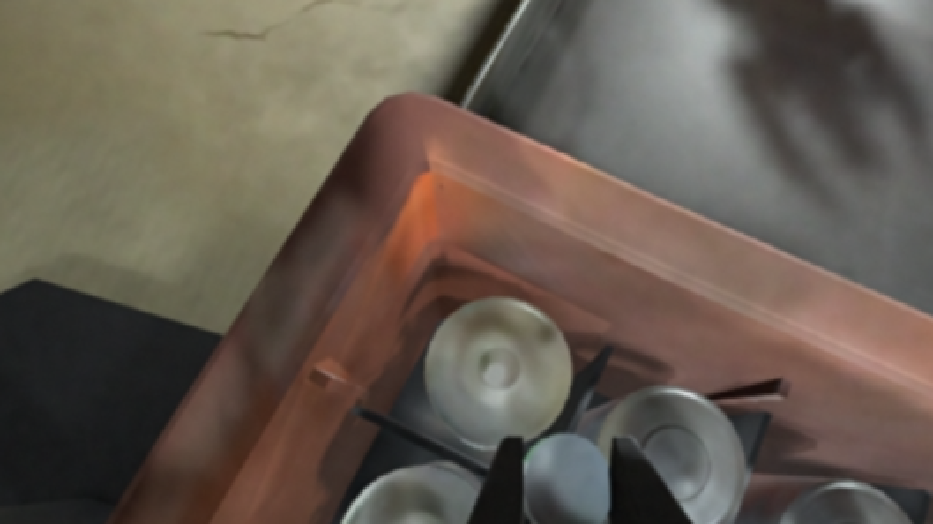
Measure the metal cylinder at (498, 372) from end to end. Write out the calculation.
Actual size ≈ 3.3 cm
Endpoints: (446, 425), (551, 319)
Size in pixels = sqrt((551 - 446)^2 + (425 - 319)^2) = 149 px
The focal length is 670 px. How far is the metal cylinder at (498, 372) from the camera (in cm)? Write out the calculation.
Distance = focal length * actual size / size in pixels = 670 * 3.3 / 149 = 14.8 cm
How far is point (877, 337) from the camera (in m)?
0.123
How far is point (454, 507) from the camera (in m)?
0.140
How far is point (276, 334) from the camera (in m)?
0.120
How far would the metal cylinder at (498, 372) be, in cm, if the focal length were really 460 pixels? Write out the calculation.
Distance = focal length * actual size / size in pixels = 460 * 3.3 / 149 = 10.2 cm
